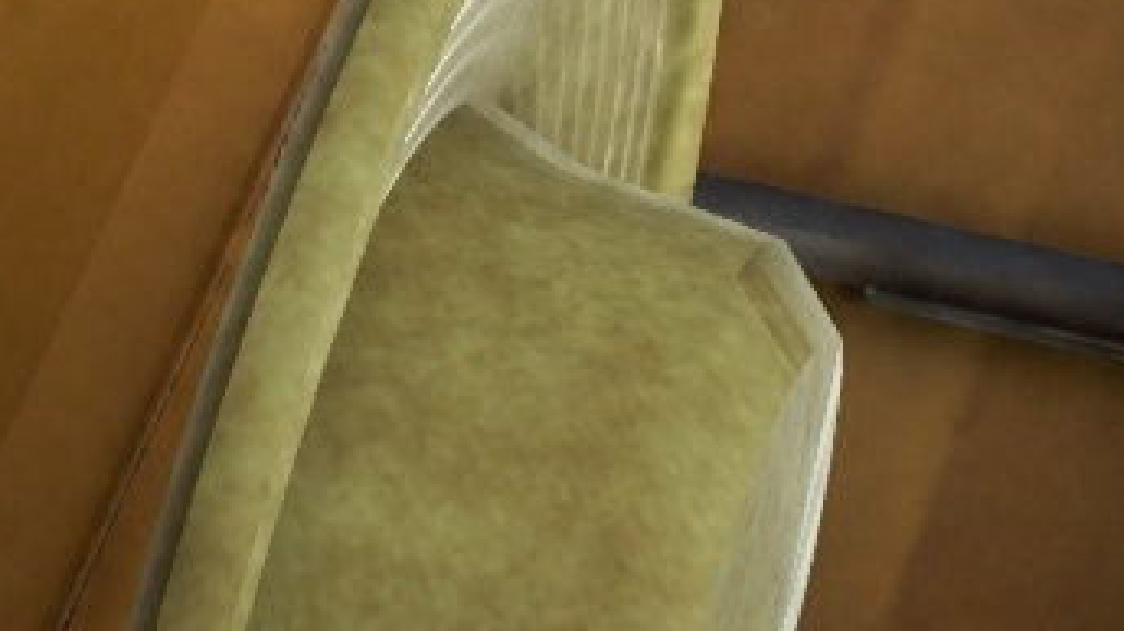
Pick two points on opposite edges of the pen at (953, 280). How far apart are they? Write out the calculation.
Actual size ≈ 1.4 cm
Edges: (945, 319), (966, 229)
Size in the image = √((966 − 945)² + (319 − 229)²) = 92 px
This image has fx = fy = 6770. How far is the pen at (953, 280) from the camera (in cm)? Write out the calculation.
Depth = focal length × actual size ÷ size in the image = 6770 × 1.4 ÷ 92 = 103.0 cm
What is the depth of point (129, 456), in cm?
52.6
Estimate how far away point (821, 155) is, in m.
1.060
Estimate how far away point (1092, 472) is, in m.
1.021
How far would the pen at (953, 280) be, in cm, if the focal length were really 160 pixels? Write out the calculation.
Depth = focal length × actual size ÷ size in the image = 160 × 1.4 ÷ 92 = 2.4 cm
